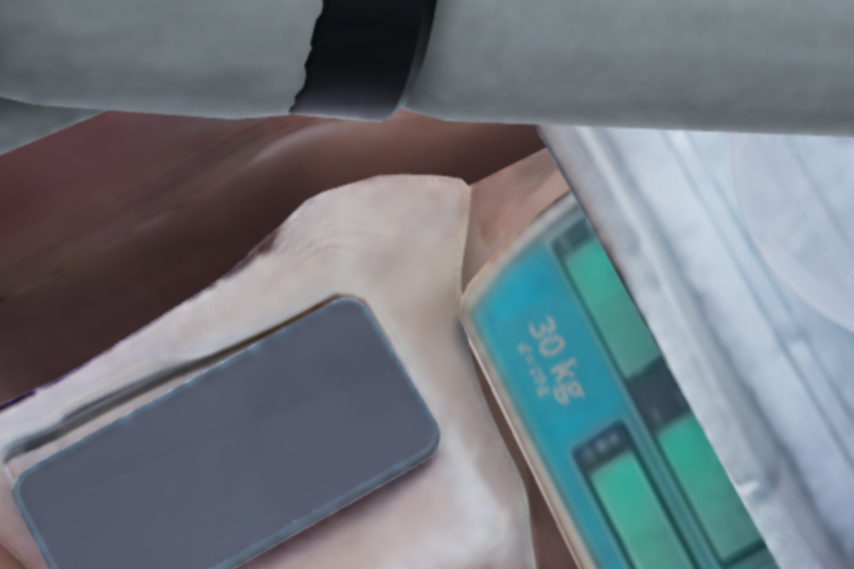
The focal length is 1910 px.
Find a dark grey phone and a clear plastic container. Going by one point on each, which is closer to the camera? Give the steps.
Dark grey phone: at (91, 518), depth ≈ 73.5 cm
Clear plastic container: at (792, 220), depth ≈ 63.8 cm
Depths: 63.8 < 73.5
Closer: clear plastic container
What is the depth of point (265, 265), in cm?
77.6
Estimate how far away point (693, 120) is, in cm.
38.6
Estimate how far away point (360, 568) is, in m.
0.736
